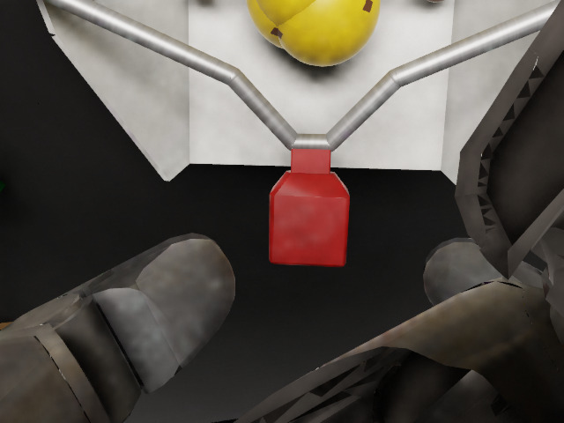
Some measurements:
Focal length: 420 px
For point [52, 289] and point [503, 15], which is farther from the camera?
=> point [52, 289]
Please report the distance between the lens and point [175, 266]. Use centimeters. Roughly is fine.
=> 6
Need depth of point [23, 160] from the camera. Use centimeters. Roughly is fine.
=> 16
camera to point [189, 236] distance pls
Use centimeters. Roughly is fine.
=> 8
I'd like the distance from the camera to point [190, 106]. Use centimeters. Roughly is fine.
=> 11
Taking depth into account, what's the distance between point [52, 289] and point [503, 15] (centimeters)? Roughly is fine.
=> 23
